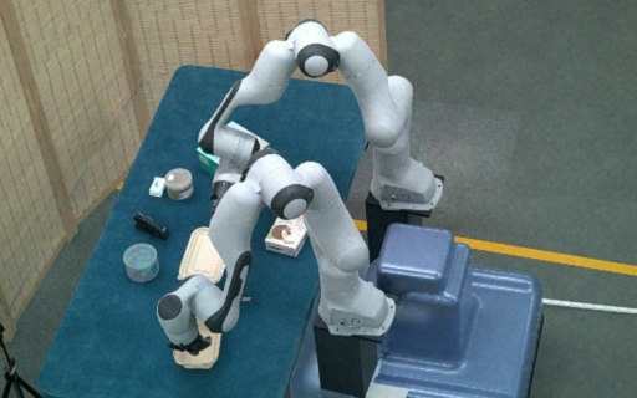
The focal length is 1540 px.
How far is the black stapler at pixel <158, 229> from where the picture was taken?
4.72 m.

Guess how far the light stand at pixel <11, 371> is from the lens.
4.79 m.

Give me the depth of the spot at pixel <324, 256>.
4.32 m.

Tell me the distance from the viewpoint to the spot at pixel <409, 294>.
4.60 m.

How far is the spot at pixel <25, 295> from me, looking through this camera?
5.50 m.

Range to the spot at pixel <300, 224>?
4.69 m.

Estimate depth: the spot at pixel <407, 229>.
4.67 m.

